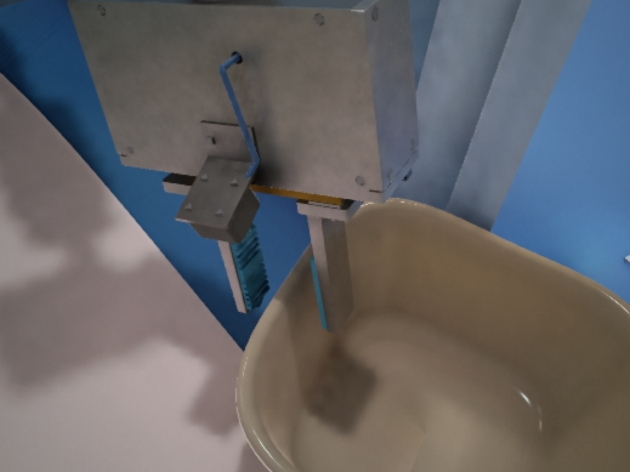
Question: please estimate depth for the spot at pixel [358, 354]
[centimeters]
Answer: 46.0cm.

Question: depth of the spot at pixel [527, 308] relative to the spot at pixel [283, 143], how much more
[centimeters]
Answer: 13.3cm.

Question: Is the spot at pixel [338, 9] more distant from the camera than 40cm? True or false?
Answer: False.

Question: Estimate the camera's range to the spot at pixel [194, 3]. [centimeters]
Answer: 29.4cm.

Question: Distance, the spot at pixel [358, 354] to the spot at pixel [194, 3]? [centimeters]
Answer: 24.9cm.

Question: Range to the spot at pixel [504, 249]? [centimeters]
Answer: 43.5cm.

